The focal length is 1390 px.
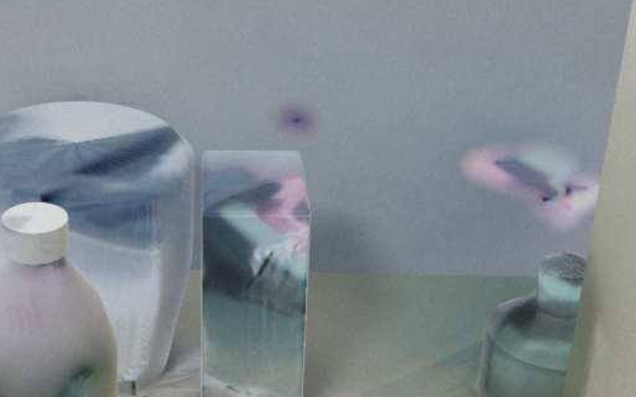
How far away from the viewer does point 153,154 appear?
0.87 meters

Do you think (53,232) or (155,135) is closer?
(53,232)

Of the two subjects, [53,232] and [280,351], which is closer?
[53,232]

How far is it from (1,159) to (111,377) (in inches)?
9.50

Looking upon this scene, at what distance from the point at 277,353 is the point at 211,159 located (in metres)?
0.13

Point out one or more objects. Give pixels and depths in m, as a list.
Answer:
- carton [268,385]: 0.883 m

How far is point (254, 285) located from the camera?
0.85 m

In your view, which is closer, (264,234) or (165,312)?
(264,234)

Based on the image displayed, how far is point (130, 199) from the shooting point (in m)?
0.83

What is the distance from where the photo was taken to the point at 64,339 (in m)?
0.63

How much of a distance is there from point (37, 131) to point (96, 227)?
0.10 m

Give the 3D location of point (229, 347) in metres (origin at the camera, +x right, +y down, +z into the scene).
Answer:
(-0.055, 0.093, 0.868)

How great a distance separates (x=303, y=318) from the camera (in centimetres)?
86.3

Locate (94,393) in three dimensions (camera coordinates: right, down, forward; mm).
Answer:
(-104, 91, 645)

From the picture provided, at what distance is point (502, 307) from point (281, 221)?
0.616ft

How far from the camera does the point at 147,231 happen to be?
2.768 feet

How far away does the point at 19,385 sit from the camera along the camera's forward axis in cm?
62.7

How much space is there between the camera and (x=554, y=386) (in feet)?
2.92
